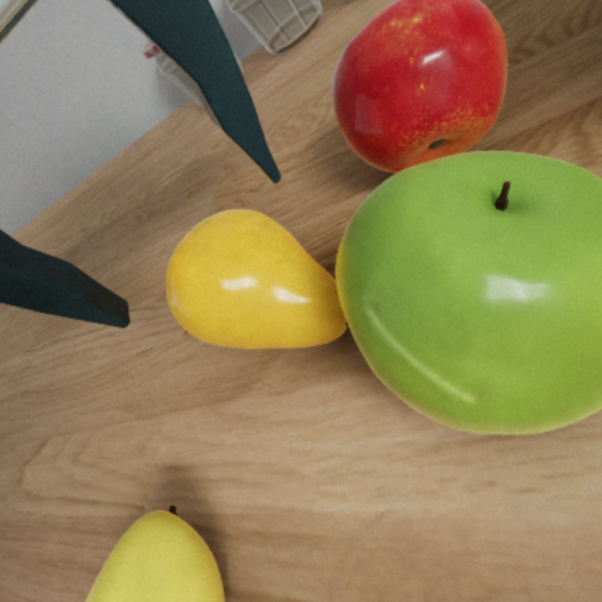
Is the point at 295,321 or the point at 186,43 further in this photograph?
the point at 295,321

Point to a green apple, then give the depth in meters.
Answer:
[502,277], 0.091 meters

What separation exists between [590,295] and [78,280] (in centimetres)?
16.2

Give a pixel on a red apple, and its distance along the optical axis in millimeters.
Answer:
(435, 57), 160 millimeters

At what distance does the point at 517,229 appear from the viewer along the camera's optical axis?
9.6cm

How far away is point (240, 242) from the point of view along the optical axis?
17.6 centimetres

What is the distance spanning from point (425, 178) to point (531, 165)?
0.027m

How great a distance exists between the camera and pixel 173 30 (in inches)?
4.36

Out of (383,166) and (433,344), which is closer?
(433,344)

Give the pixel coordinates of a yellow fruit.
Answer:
(263, 264)

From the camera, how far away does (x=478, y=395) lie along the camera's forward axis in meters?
0.101

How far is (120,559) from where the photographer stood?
13.9 cm

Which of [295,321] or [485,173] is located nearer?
[485,173]

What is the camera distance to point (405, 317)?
0.332ft

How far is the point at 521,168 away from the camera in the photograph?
112 mm

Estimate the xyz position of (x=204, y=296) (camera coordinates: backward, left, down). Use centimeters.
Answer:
(-17.2, 4.2, -0.4)

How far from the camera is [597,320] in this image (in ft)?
0.301

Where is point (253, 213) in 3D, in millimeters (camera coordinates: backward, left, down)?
(-195, 24, -45)

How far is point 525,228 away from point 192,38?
106 millimetres
